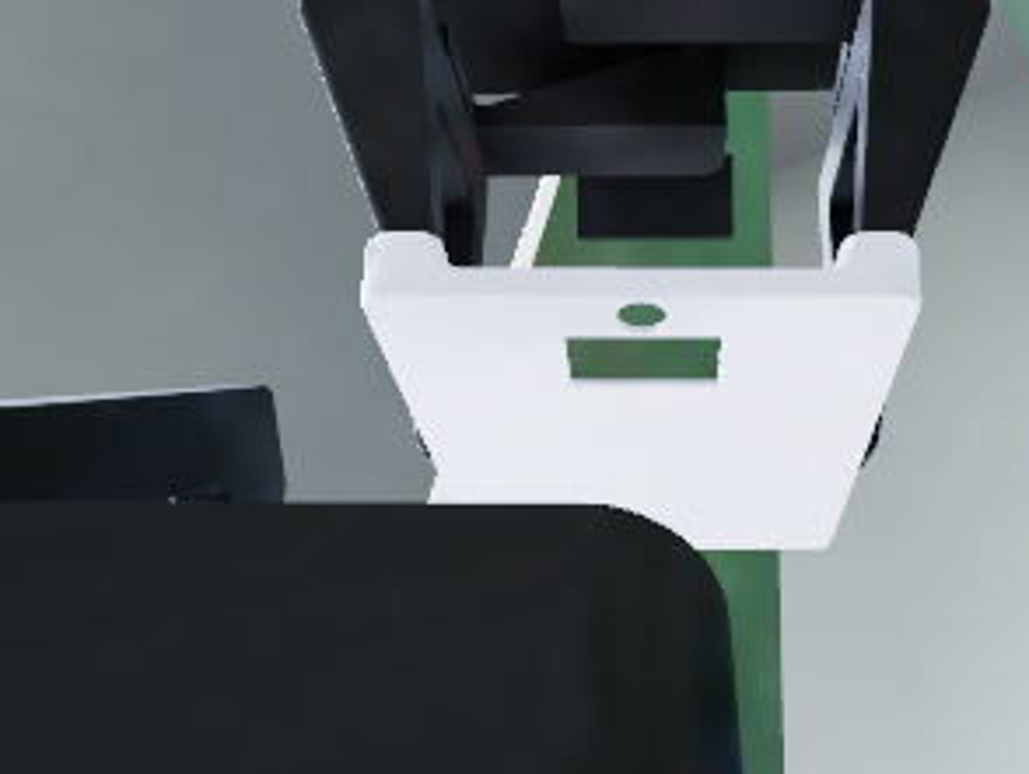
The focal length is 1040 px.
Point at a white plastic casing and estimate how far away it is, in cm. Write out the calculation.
Pixel: (831, 355)
Opposite edges: (403, 390), (888, 390)
Apparent span = 888 - 403 = 485 px
True span: about 6.6 cm
Depth = focal length * true span / apparent span = 1040 * 6.6 / 485 = 14.2 cm
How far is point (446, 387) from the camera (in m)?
0.14
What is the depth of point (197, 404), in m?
0.10
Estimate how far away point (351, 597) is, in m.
0.04
